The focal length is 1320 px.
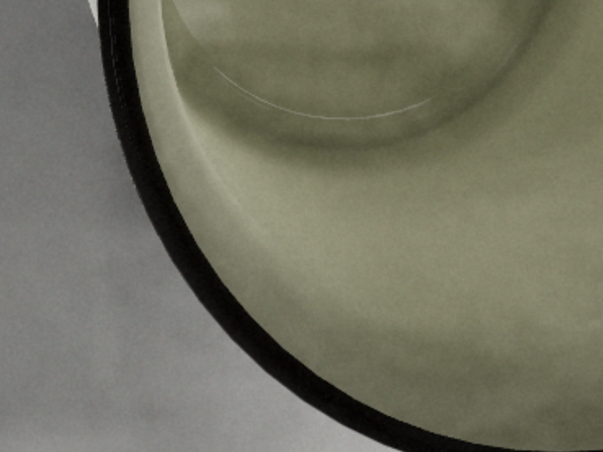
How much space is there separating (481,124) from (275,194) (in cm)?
4.6

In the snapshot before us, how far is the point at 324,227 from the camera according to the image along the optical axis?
0.15 m

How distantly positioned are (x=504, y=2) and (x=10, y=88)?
8.9 centimetres

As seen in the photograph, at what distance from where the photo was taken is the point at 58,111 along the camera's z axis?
233mm

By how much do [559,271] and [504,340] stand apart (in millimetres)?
19

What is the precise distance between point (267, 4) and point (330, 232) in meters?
0.05

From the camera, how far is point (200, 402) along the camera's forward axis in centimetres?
23.8

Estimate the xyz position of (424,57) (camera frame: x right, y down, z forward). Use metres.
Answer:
(0.018, -0.025, 0.196)

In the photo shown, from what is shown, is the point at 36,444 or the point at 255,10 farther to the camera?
the point at 36,444

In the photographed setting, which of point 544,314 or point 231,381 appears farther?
point 231,381

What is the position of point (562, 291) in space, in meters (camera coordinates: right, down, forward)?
(0.027, 0.007, 0.139)

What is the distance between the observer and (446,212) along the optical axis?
16.9cm

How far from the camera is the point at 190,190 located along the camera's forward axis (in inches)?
4.11

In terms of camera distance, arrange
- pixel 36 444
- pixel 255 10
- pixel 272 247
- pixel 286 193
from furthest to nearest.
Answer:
pixel 36 444 > pixel 255 10 > pixel 286 193 > pixel 272 247

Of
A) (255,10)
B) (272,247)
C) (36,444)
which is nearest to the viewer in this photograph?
(272,247)

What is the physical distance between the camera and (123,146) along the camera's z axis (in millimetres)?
97

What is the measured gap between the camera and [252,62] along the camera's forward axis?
191 mm

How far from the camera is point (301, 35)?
19.2cm

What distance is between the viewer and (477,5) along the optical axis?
7.71 inches

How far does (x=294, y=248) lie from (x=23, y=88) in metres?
0.12

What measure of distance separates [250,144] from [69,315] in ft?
0.20

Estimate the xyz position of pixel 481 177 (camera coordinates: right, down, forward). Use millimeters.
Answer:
(24, -7, 178)
